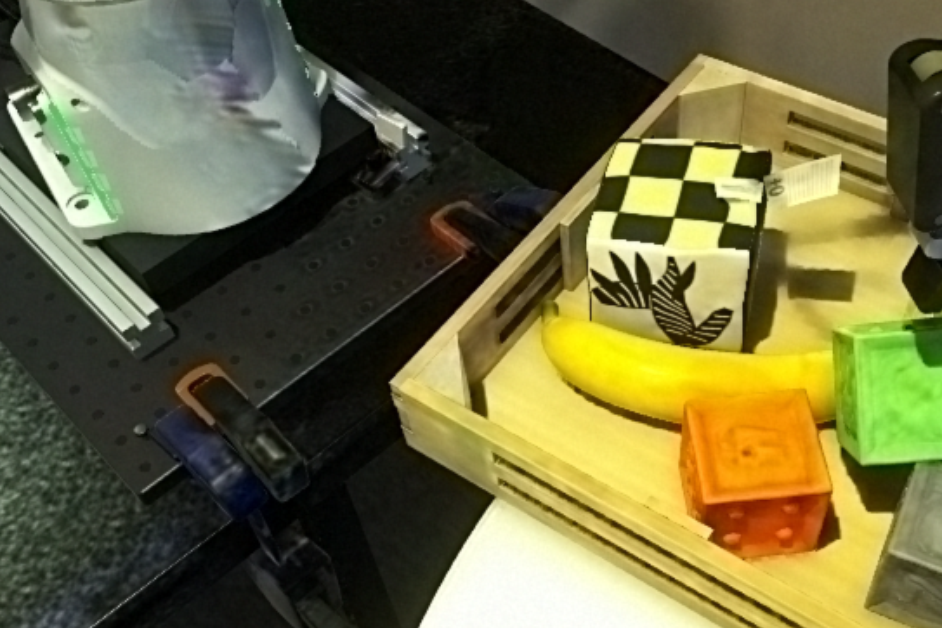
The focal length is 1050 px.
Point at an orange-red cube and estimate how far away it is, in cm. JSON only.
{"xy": [753, 493], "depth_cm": 42.9}
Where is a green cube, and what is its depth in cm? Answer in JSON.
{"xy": [883, 389], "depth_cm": 42.9}
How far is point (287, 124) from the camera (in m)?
0.608
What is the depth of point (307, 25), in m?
0.807
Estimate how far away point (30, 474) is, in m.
0.582
